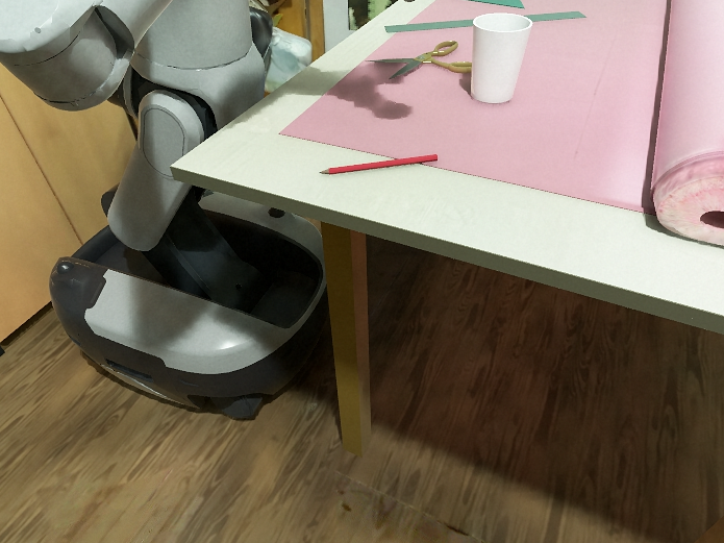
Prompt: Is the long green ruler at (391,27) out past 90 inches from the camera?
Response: no

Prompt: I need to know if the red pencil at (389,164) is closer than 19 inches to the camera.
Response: no

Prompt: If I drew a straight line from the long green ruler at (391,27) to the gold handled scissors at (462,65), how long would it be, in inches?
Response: ~9.7 inches

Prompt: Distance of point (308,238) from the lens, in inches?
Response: 58.0 inches from the camera.

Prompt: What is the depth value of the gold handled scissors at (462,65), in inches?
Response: Depth: 35.4 inches.

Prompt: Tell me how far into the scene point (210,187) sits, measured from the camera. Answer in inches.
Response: Point (210,187) sits about 27.1 inches away.

